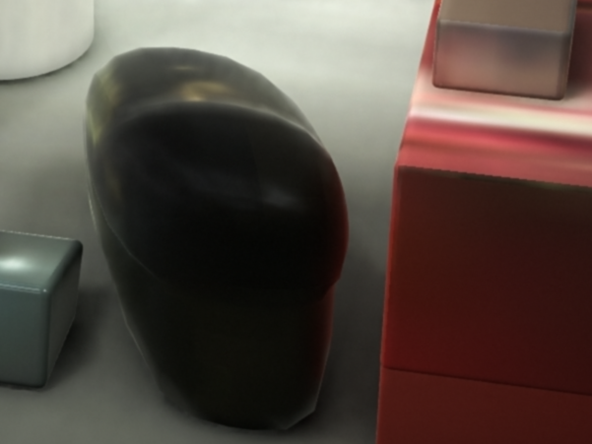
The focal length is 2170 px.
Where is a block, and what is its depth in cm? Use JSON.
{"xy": [519, 44], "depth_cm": 48.1}
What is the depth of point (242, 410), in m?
0.51
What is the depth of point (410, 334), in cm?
48.2
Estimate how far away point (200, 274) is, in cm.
49.1
